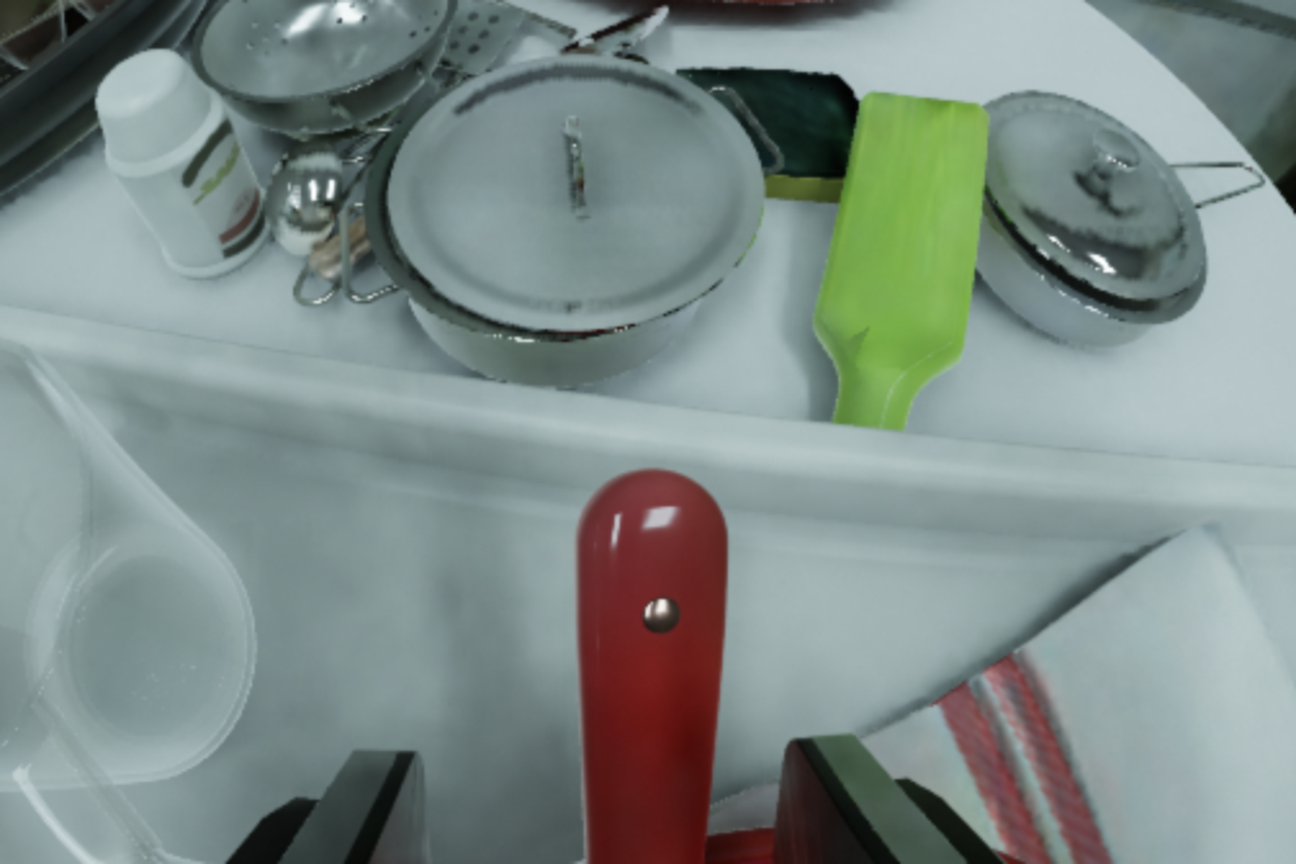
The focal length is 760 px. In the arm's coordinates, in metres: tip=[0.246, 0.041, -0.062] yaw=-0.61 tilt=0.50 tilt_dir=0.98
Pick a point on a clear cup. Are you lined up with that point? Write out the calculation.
Clear cup: pixel (60, 651)
Spot straight below the gripper: (600, 801)
Error right in the image ≈ -0.075 m
Error up in the image ≈ 0.012 m
Image right, in the arm's axes = (cos(yaw), sin(yaw)) = (cos(-0.61), sin(-0.61)) = (0.820, -0.573)
Image up, in the arm's axes = (-sin(yaw), cos(yaw)) = (0.573, 0.820)
Move = error right · image right + error up · image up = -0.075 · (0.820, -0.573) + 0.012 · (0.573, 0.820) = (-0.055, 0.053) m
New position = tip + move = (0.246, 0.041) + (-0.055, 0.053) = (0.191, 0.094) m
Length of the move = √((-0.055)² + 0.053²) = 0.076 m
Lined up (within 0.02 m)? 0.076 ≥ 0.02, so no
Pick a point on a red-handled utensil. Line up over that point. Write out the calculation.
Red-handled utensil: pixel (631, 852)
Spot straight below the gripper: (600, 801)
Error right in the image ≈ 0.004 m
Error up in the image ≈ -0.007 m
Image right, in the arm's axes = (cos(yaw), sin(yaw)) = (cos(-0.61), sin(-0.61)) = (0.820, -0.573)
Image up, in the arm's axes = (-sin(yaw), cos(yaw)) = (0.573, 0.820)
Move = error right · image right + error up · image up = 0.004 · (0.820, -0.573) + (-0.007) · (0.573, 0.820) = (-0.001, -0.008) m
New position = tip + move = (0.246, 0.041) + (-0.001, -0.008) = (0.245, 0.033) m
Length of the move = √((-0.001)² + (-0.008)²) = 0.008 m
Lined up before moving (within 0.02 m)? 0.008 < 0.02, so yes
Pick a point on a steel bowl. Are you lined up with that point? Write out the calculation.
Steel bowl: pixel (297, 101)
Spot straight below the gripper: (600, 801)
Error right in the image ≈ -0.089 m
Error up in the image ≈ 0.179 m
Image right, in the arm's axes = (cos(yaw), sin(yaw)) = (cos(-0.61), sin(-0.61)) = (0.820, -0.573)
Image up, in the arm's axes = (-sin(yaw), cos(yaw)) = (0.573, 0.820)
Move = error right · image right + error up · image up = -0.089 · (0.820, -0.573) + 0.179 · (0.573, 0.820) = (0.030, 0.198) m
New position = tip + move = (0.246, 0.041) + (0.030, 0.198) = (0.276, 0.239) m
Length of the move = √(0.030² + 0.198²) = 0.200 m
Lined up (within 0.02 m)? 0.200 ≥ 0.02, so no
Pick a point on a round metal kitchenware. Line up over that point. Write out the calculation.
Round metal kitchenware: pixel (1071, 191)
Spot straight below the gripper: (600, 801)
Error right in the image ≈ 0.153 m
Error up in the image ≈ 0.152 m
Image right, in the arm's axes = (cos(yaw), sin(yaw)) = (cos(-0.61), sin(-0.61)) = (0.820, -0.573)
Image up, in the arm's axes = (-sin(yaw), cos(yaw)) = (0.573, 0.820)
Move = error right · image right + error up · image up = 0.153 · (0.820, -0.573) + 0.152 · (0.573, 0.820) = (0.213, 0.037) m
New position = tip + move = (0.246, 0.041) + (0.213, 0.037) = (0.459, 0.078) m
Length of the move = √(0.213² + 0.037²) = 0.216 m
Lined up before moving (within 0.02 m)? 0.216 ≥ 0.02, so no
